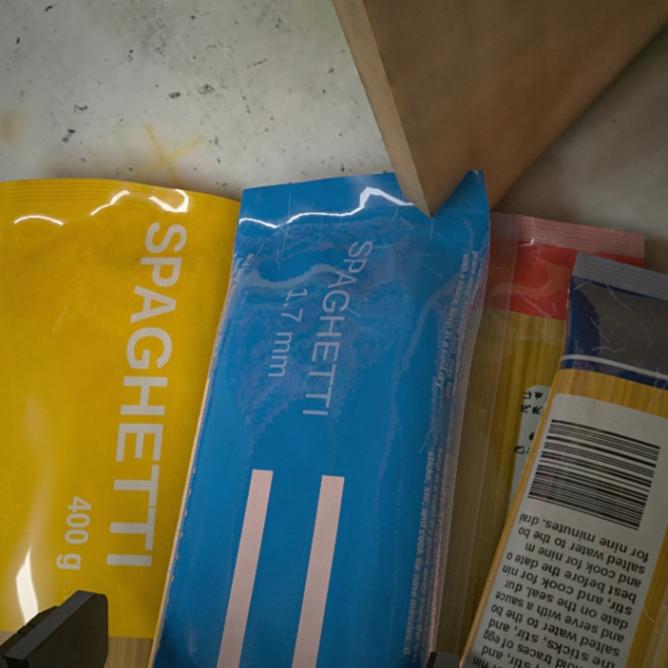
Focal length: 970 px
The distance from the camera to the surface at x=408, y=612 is 23.0 cm.
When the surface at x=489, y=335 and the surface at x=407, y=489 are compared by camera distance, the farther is the surface at x=489, y=335.
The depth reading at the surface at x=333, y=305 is 26.0 cm.
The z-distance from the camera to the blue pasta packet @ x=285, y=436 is 25.1 cm.
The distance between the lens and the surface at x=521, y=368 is 27.0 cm.
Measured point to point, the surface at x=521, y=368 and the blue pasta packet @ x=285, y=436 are 6.9 cm apart.
